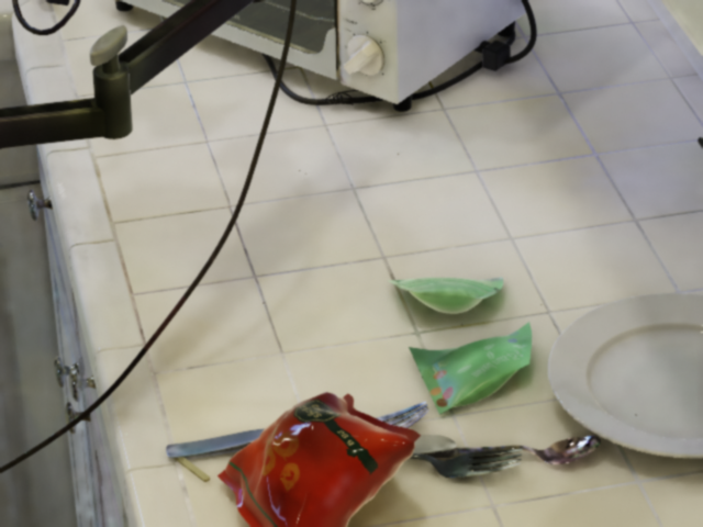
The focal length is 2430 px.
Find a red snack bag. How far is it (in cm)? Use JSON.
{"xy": [342, 461], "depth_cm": 172.8}
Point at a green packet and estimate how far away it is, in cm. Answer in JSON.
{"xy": [431, 290], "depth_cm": 194.7}
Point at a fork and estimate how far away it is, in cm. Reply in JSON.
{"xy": [454, 466], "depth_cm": 181.9}
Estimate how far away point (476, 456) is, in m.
1.821
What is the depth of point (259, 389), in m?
1.910
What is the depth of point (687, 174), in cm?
215.7
